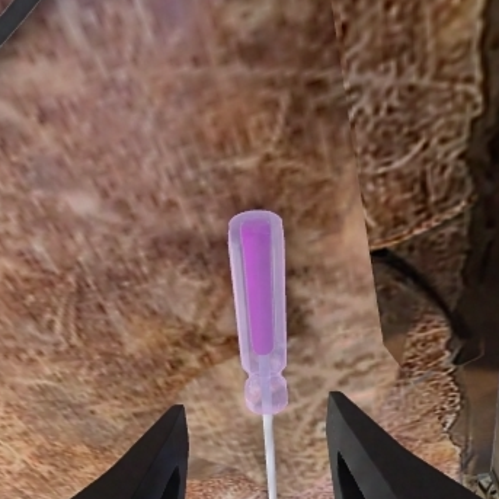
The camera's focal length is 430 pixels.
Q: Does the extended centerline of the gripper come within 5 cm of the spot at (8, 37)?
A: no
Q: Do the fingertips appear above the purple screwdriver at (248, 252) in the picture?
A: No.
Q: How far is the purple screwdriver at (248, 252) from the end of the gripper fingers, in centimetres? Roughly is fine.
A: The fingertips are 4 cm from the purple screwdriver at (248, 252).
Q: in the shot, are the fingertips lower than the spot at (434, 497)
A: No.
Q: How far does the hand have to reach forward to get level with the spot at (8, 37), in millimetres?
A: About 36 mm along the axis.
